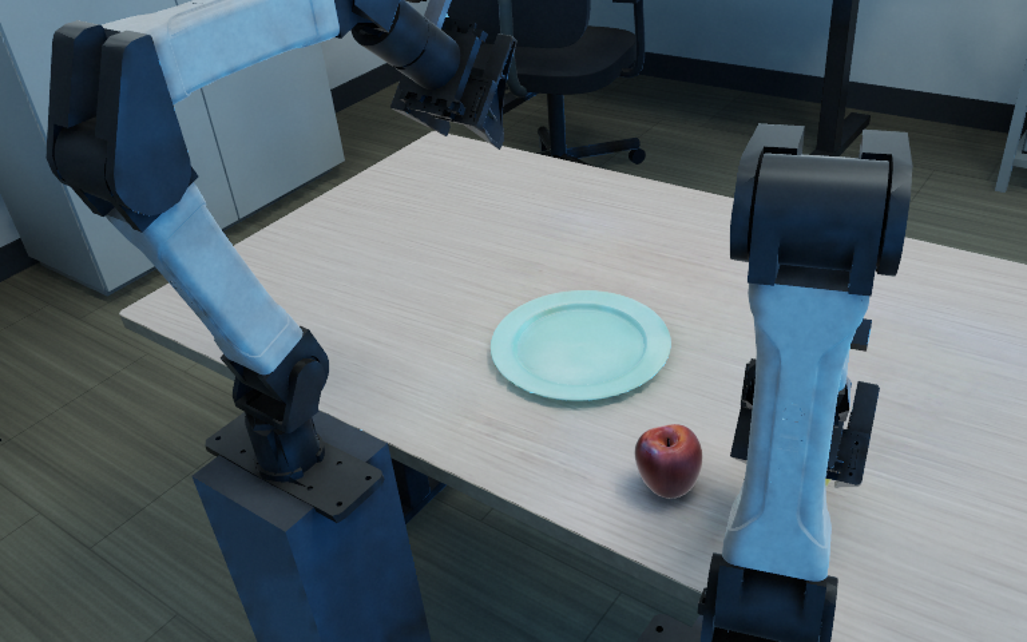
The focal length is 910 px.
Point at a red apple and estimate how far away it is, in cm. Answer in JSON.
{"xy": [667, 474], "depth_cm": 95.0}
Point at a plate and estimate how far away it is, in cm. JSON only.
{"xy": [555, 355], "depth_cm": 121.3}
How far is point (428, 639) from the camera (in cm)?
111.4
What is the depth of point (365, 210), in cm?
161.4
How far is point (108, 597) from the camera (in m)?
1.815
